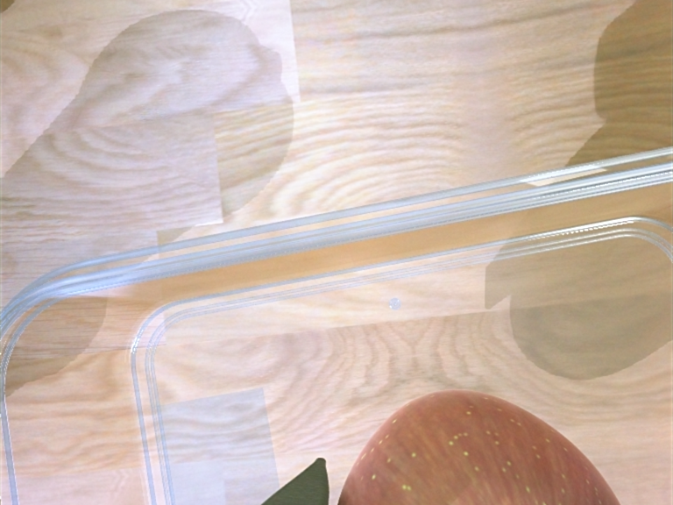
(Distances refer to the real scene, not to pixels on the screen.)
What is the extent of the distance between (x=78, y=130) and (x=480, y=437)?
0.214 m

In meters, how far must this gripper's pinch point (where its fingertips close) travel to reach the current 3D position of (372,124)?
0.157

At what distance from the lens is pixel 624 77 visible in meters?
0.215

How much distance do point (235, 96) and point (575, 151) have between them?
15.1 centimetres

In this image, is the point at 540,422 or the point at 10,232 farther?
the point at 10,232

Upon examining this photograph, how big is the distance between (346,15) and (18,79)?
0.154 meters

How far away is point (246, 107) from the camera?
0.224 m

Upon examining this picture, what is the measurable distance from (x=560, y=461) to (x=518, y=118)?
0.508 ft

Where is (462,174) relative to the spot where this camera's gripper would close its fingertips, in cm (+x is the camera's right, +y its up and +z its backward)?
(2.0, 10.7, -8.4)

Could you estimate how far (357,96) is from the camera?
0.221 metres

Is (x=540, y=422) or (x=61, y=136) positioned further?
(x=61, y=136)

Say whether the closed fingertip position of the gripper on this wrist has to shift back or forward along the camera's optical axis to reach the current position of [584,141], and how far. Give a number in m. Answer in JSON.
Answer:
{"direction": "forward", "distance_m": 0.082}

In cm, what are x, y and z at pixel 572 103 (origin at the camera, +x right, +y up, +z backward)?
(10.2, 6.4, -21.6)

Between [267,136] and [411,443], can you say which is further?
[267,136]

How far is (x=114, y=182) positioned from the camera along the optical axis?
22.5cm

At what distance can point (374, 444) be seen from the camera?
122mm

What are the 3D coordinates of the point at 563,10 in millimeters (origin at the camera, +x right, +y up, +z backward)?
(99, 106, -219)

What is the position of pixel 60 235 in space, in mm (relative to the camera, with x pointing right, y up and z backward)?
(-124, 8, -225)

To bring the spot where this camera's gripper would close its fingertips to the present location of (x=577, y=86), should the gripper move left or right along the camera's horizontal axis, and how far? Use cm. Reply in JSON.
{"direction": "right", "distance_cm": 7.0}

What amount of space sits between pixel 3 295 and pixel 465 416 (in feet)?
0.693

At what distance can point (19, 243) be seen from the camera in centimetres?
22.5

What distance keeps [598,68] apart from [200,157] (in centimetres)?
17.9

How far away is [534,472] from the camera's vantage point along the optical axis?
10.0cm

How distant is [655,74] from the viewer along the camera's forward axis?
215 millimetres

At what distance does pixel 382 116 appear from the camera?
22.0 cm
